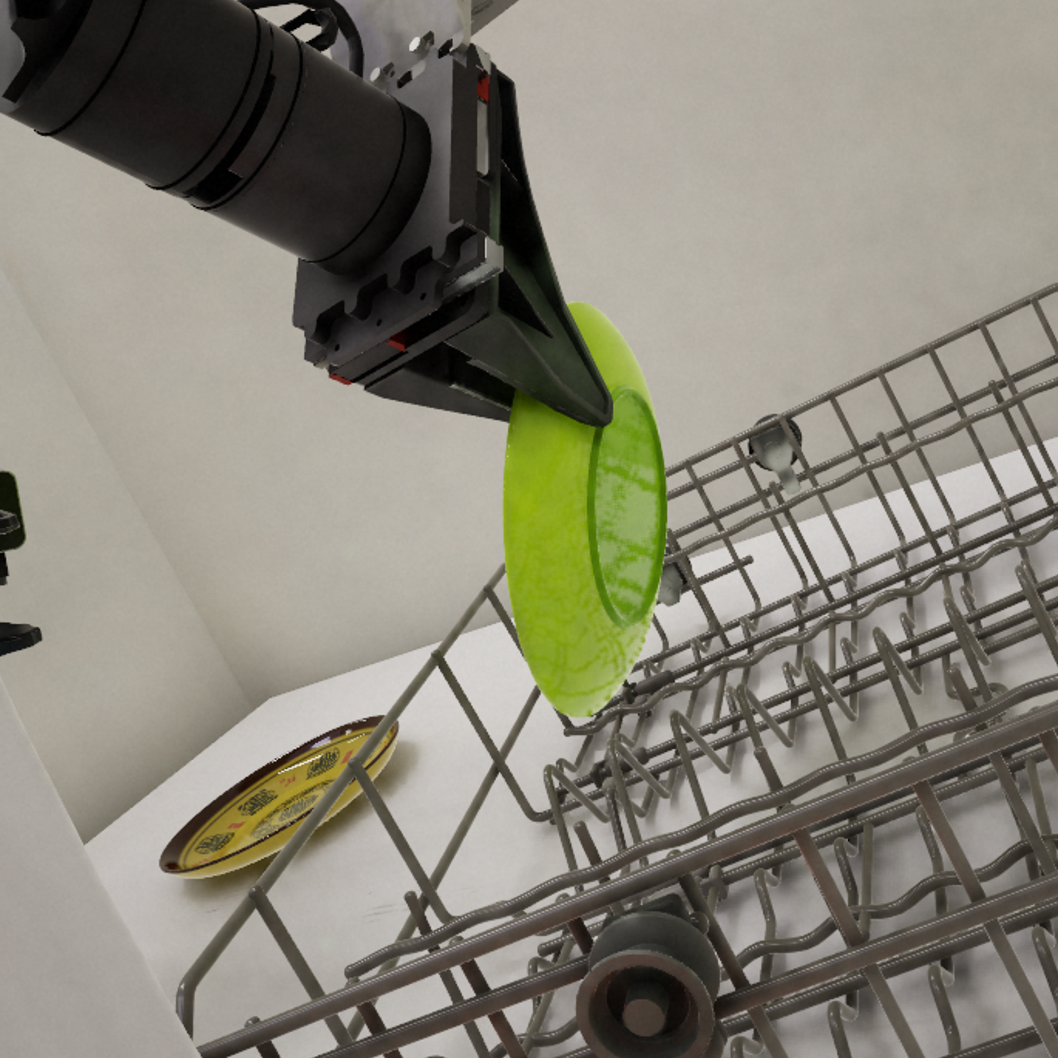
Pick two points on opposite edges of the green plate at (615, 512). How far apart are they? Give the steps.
Actual size: about 14.8 cm
Opposite edges: (584, 302), (584, 718)
Apparent size = 718 - 302 = 416 px
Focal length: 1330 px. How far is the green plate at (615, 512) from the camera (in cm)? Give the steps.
Depth = focal length * actual size / apparent size = 1330 * 14.8 / 416 = 47.3 cm
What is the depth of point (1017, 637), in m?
0.535
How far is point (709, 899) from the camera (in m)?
0.452
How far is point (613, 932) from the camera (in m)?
0.289
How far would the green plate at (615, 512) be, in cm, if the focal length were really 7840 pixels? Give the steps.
Depth = focal length * actual size / apparent size = 7840 * 14.8 / 416 = 278.9 cm
